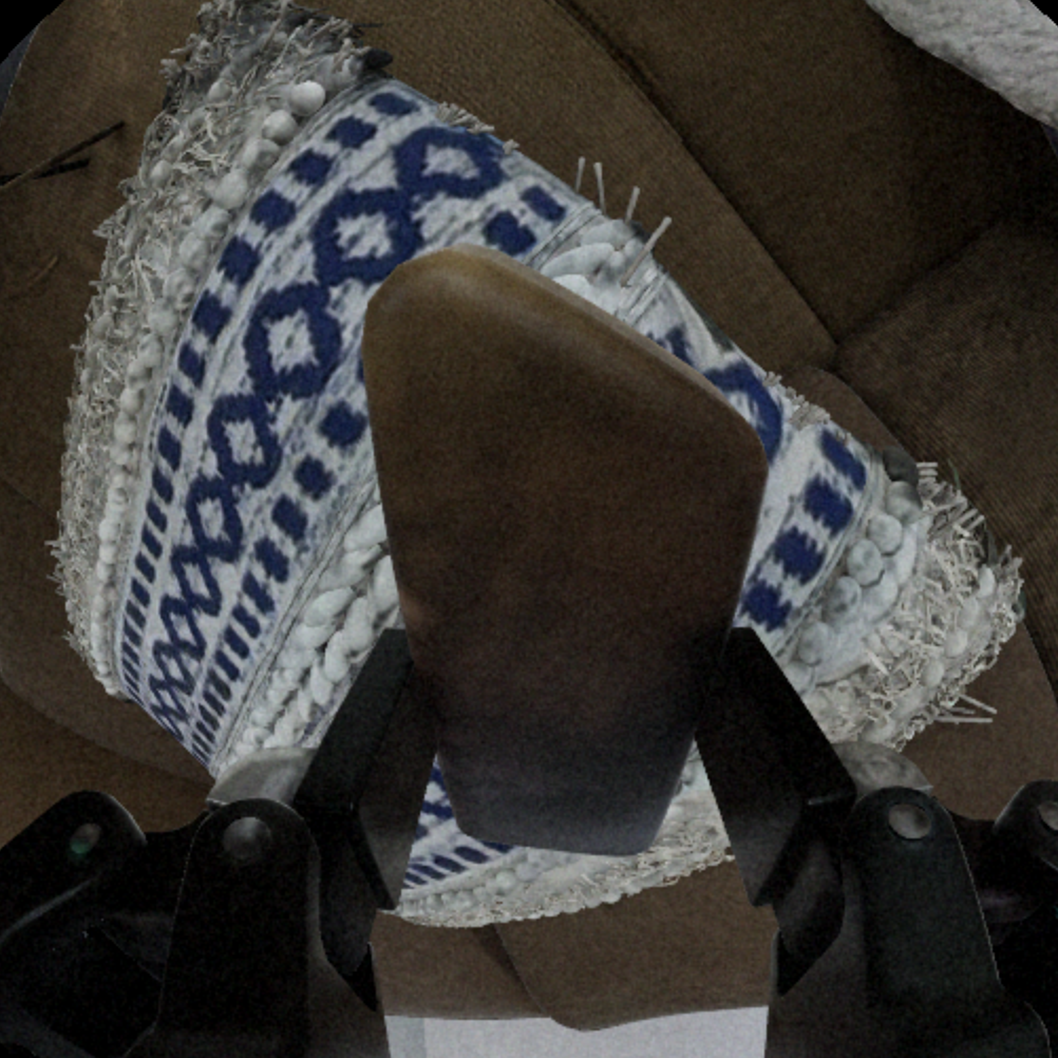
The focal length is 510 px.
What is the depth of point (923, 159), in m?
0.204
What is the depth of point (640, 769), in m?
0.085
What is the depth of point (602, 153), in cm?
21.3
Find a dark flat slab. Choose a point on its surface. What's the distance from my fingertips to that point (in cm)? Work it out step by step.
Where the fingertips would meet: at (567, 674), depth ≈ 8.1 cm
Dark flat slab: at (512, 478), depth ≈ 4.7 cm
Ahead = object depth − fingertip depth = 4.7 − 8.1 = -3.4 cm
Right of the fingertips ≈ -0.7 cm
Down from the fingertips ≈ -2.7 cm
Straight-line distance = √(ahead² + right² + down²) = √((-3.4)² + (-0.7)² + (-2.7)²) = 4.4 cm
